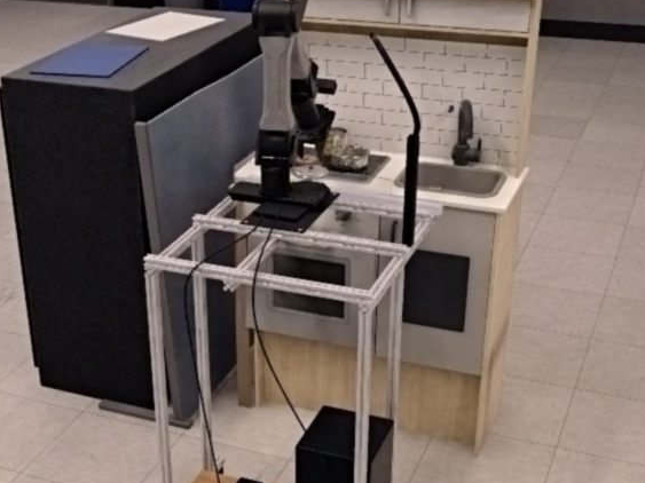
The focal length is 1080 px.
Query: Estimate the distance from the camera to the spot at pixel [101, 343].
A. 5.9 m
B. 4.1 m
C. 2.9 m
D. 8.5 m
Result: C
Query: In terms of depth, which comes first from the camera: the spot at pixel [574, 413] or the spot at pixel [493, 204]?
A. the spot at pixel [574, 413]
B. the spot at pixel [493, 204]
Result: B
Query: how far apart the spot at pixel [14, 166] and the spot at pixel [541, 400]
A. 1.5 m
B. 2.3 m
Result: A
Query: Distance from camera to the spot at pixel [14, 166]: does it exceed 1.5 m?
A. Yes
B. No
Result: A
